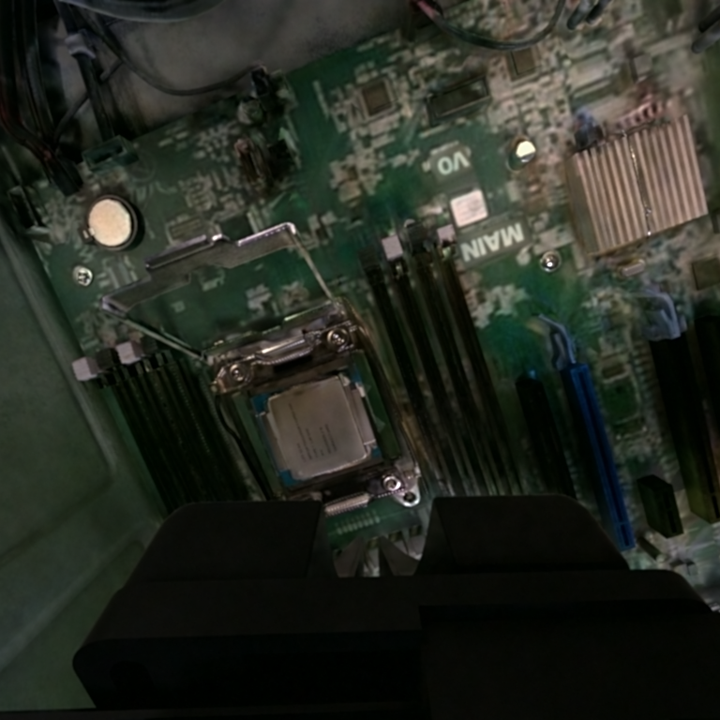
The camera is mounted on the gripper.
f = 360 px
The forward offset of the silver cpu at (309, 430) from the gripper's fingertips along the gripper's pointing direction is 1.2 inches.
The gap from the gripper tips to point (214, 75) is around 8.3 inches.
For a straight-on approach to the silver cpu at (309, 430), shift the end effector 1.1 inches left and 1.4 inches up.
